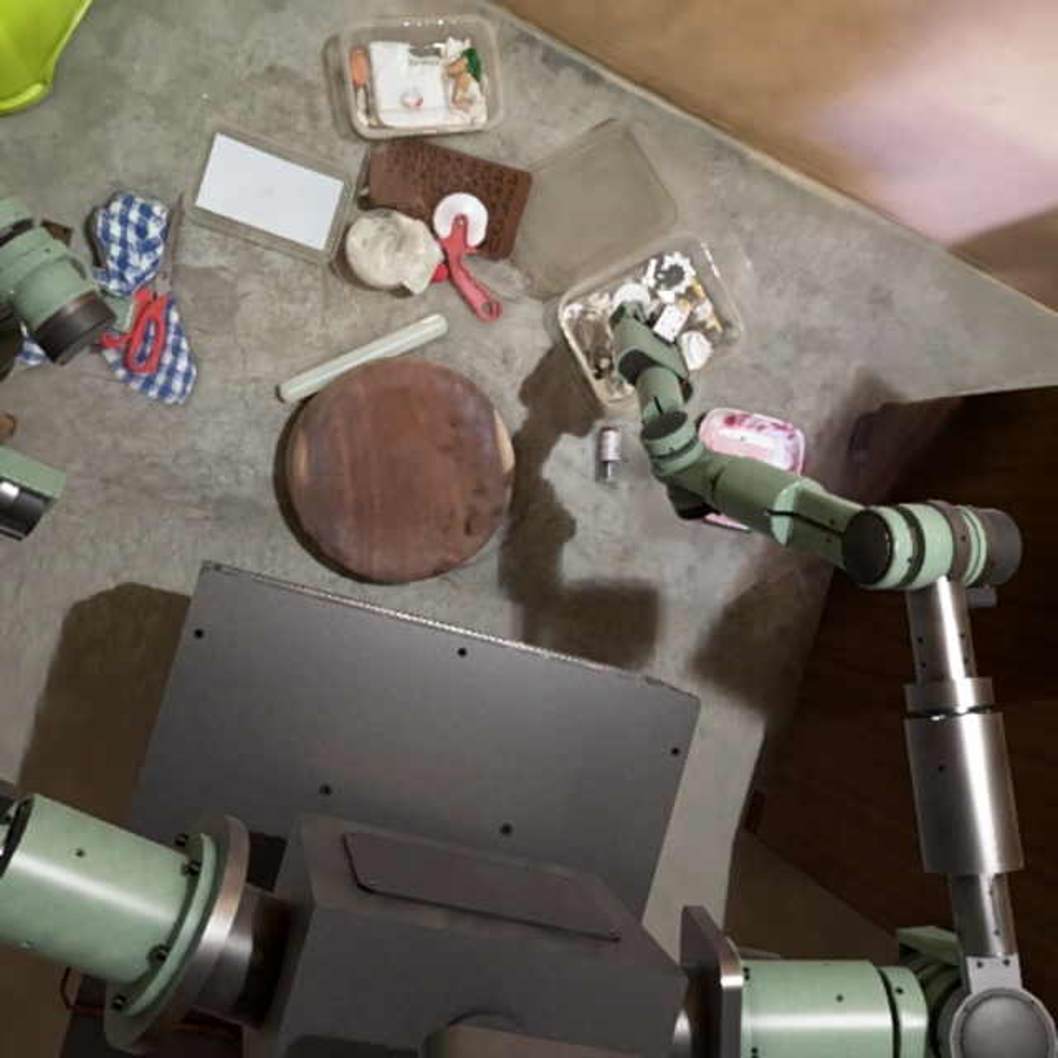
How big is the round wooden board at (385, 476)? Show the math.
Real size: about 28.4 cm
Opposite edges: (299, 520), (502, 418)
Size in the image = sqrt((502 - 299)^2 + (520 - 418)^2) = 227 px
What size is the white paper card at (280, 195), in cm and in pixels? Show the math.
Real size: about 16.0 cm
Opposite edges: (206, 169), (333, 215)
Size in the image = sqrt((333 - 206)^2 + (215 - 169)^2) = 135 px
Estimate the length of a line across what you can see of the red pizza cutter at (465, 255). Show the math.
Real size: about 15.1 cm
Opposite edges: (455, 193), (474, 312)
Size in the image = sqrt((474 - 455)^2 + (312 - 193)^2) = 121 px
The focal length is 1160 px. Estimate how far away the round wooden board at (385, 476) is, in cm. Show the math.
Depth = focal length * real size / size in the image = 1160 * 28.4 / 227 = 145.1 cm
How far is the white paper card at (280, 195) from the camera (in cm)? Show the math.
Depth = focal length * real size / size in the image = 1160 * 16.0 / 135 = 137.5 cm
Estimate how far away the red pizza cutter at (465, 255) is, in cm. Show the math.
Depth = focal length * real size / size in the image = 1160 * 15.1 / 121 = 144.8 cm
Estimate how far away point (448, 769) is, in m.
1.16
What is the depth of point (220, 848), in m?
0.81
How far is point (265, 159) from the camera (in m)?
1.43
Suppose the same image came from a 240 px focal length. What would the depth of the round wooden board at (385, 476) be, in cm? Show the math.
Depth = focal length * real size / size in the image = 240 * 28.4 / 227 = 30.0 cm
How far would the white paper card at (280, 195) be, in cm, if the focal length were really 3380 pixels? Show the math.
Depth = focal length * real size / size in the image = 3380 * 16.0 / 135 = 400.6 cm
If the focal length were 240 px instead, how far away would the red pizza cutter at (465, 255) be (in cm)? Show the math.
Depth = focal length * real size / size in the image = 240 * 15.1 / 121 = 30.0 cm
